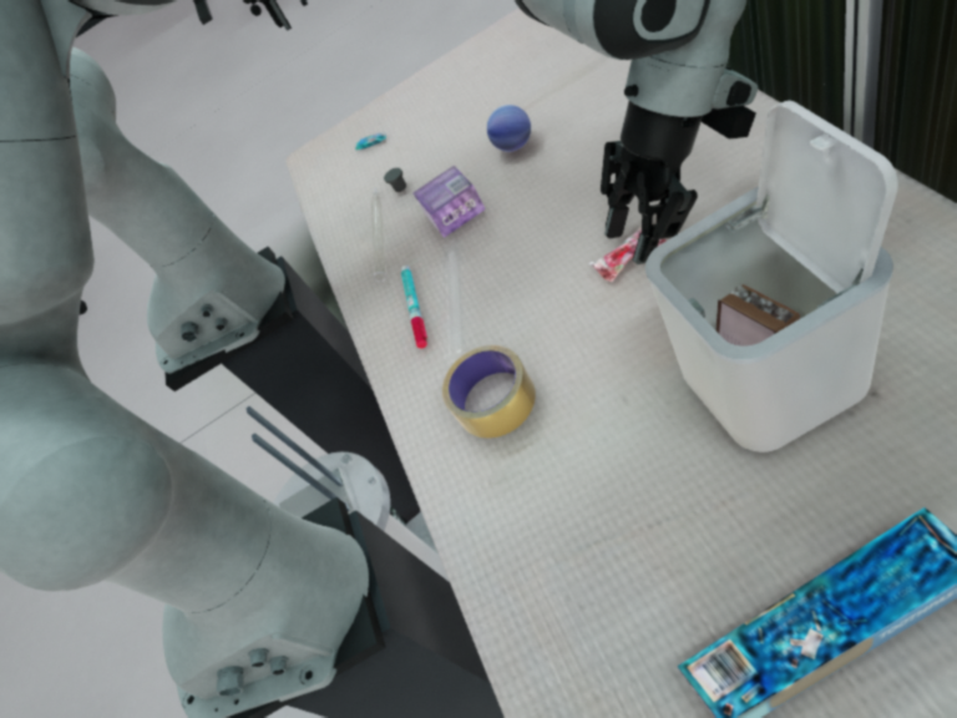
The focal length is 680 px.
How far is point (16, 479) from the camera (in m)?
0.348
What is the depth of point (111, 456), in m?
0.372
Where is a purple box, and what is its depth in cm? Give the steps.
Location: (439, 202)
Edges: (434, 178), (464, 222)
Size in the image = √((464 − 434)² + (222 − 178)²) = 53 px
Actual size ≈ 7.8 cm
Distance = focal length × actual size / size in the image = 680 × 7.8 / 53 = 100.1 cm
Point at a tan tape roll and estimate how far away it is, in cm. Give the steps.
Location: (515, 406)
Edges: (462, 356), (518, 426)
Size in the image = √((518 − 462)² + (426 − 356)²) = 90 px
Actual size ≈ 10.0 cm
Distance = focal length × actual size / size in the image = 680 × 10.0 / 90 = 75.6 cm
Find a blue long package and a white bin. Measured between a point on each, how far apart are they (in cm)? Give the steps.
Blue long package: pixel (825, 616), depth ≈ 47.4 cm
White bin: pixel (833, 233), depth ≈ 49.9 cm
Gap in the image plane ≈ 27.1 cm
Depth gap = 49.9 − 47.4 = 2.5 cm
Total distance = √(gap in the image plane² + depth gap²) = √(27.1² + 2.5²) = 27.2 cm
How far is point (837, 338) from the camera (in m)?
0.502
